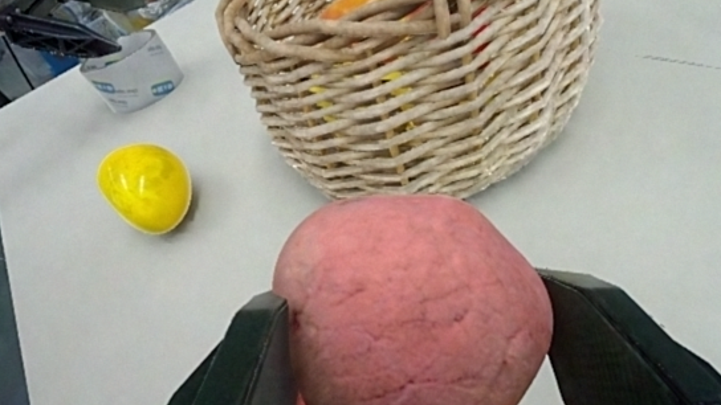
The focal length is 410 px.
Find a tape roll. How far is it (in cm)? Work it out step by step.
Pixel: (131, 73)
Opposite edges: (100, 95), (168, 49)
Size in pixels = sqrt((168 - 100)^2 + (95 - 49)^2) = 82 px
Actual size: about 8.3 cm
Distance = focal length * actual size / size in pixels = 410 * 8.3 / 82 = 41.5 cm
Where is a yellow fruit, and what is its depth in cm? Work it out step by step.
Pixel: (139, 195)
Opposite edges: (114, 150), (181, 218)
Size in pixels = sqrt((181 - 114)^2 + (218 - 150)^2) = 95 px
Actual size: about 5.8 cm
Distance = focal length * actual size / size in pixels = 410 * 5.8 / 95 = 25.0 cm
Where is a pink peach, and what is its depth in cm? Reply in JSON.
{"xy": [392, 335], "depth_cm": 6.1}
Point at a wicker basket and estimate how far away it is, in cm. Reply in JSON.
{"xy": [353, 166], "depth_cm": 20.6}
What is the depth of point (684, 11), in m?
0.28
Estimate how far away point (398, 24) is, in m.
0.15
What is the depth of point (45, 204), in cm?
35.3
